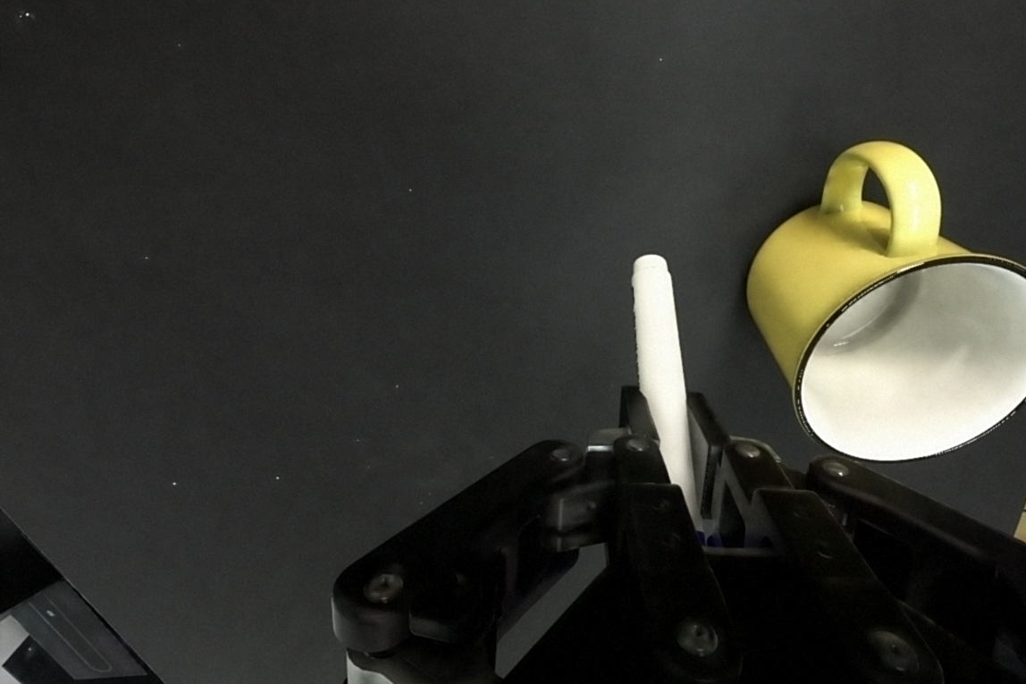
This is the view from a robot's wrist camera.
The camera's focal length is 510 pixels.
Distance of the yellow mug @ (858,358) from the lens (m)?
0.265 meters
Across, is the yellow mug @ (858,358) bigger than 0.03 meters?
yes
